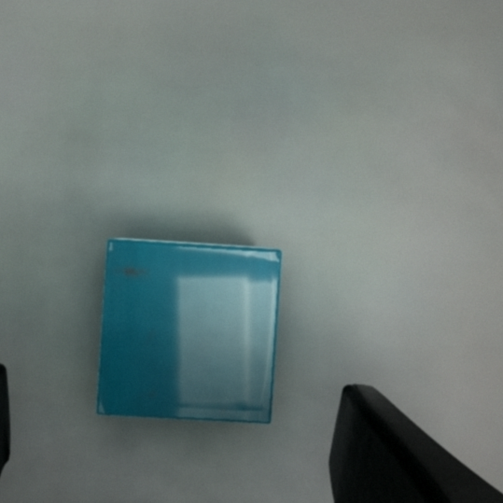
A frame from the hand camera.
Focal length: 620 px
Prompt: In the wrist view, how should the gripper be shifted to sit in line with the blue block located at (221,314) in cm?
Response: Right 1.0cm, up 1.1cm.

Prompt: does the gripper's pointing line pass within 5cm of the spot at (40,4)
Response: No.

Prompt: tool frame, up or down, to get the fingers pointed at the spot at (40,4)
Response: Up.

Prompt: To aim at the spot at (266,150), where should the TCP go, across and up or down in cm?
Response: Right 2.5cm, up 3.7cm.

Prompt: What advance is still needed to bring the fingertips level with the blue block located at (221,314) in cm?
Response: 2.0cm.

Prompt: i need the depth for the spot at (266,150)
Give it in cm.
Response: 17.9cm.

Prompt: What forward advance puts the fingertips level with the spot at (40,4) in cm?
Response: 8.5cm.

